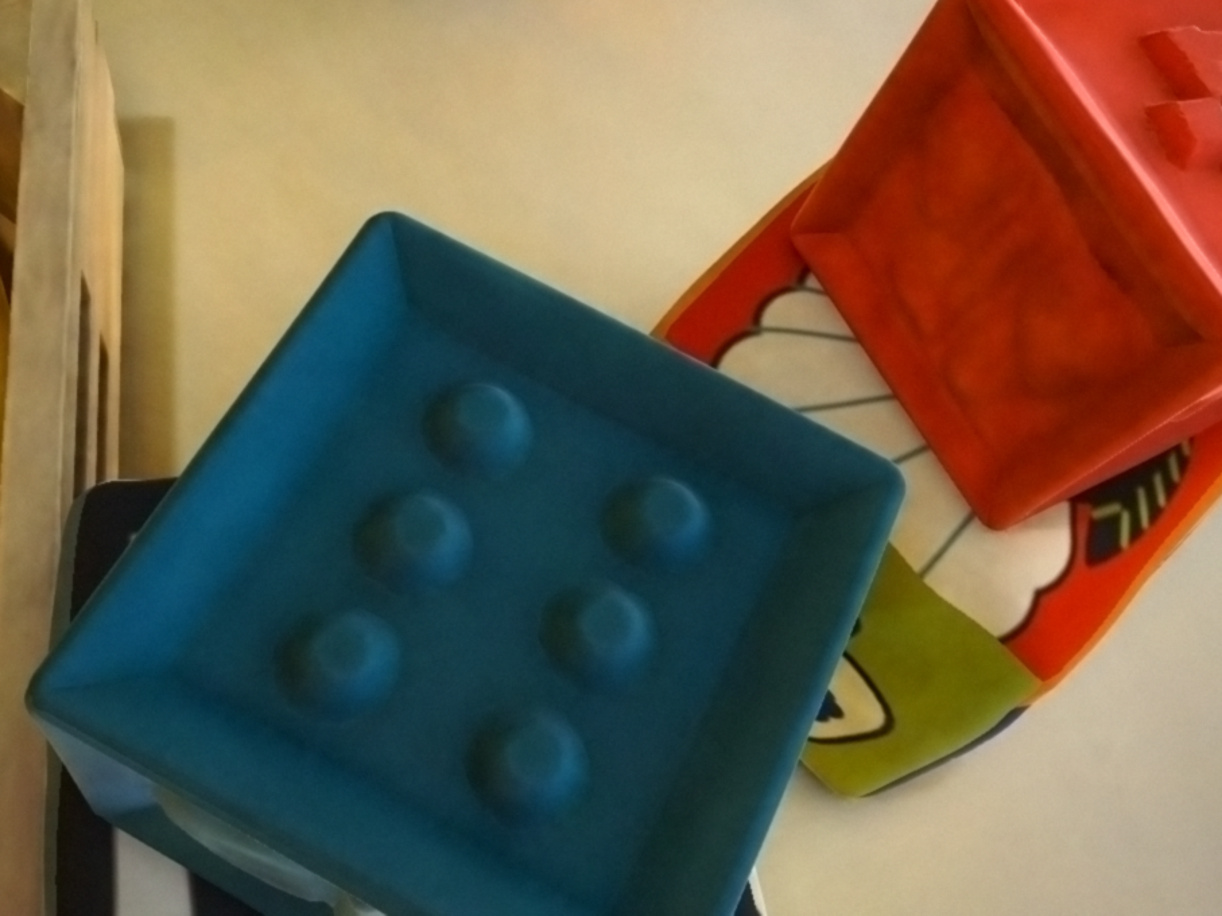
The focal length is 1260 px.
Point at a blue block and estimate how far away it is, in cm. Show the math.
Position in the image: (613, 551)
Edge pixels: (175, 481), (784, 792)
Apparent size = sqrt((784 - 175)^2 + (792 - 481)^2) = 684 px
Real size ≈ 5.4 cm
Depth = focal length * real size / apparent size = 1260 * 5.4 / 684 = 9.9 cm
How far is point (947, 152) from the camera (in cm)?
15.3
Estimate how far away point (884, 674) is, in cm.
18.7
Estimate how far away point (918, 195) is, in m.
0.16
